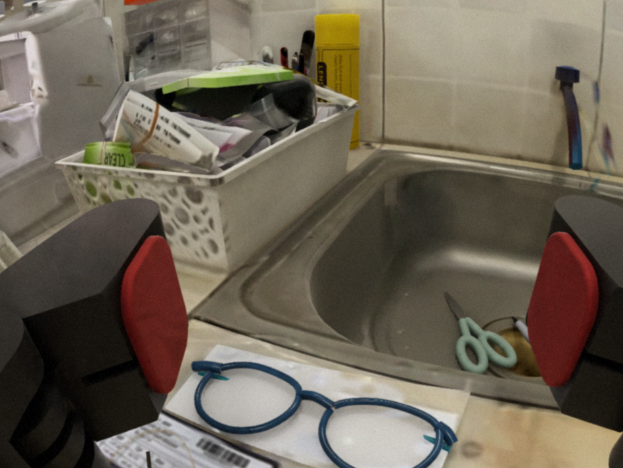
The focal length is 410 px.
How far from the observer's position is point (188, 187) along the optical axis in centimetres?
25.9

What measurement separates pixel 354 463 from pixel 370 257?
30.9cm

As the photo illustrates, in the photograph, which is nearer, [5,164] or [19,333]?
[19,333]

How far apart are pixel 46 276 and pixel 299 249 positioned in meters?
0.250

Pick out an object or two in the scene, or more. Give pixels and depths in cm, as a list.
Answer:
- white basket [243, 218]: 28.9 cm

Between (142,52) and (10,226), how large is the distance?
0.397 meters

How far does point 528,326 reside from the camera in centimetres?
10.1

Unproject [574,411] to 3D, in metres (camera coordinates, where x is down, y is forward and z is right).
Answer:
(0.042, 0.076, 0.061)

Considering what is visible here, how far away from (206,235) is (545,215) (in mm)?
414

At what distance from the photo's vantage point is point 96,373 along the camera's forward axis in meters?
0.078

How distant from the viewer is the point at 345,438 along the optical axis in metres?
0.161

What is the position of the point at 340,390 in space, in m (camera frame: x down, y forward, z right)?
(0.075, 0.186, 0.013)

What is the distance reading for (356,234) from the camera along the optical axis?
1.305 ft

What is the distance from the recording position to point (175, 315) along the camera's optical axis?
0.101 m

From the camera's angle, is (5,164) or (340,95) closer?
(5,164)

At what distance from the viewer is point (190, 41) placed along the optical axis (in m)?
0.549

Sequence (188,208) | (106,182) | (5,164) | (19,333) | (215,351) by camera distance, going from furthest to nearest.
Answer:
(5,164) > (106,182) > (188,208) > (215,351) > (19,333)

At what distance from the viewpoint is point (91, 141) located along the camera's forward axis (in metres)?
0.408
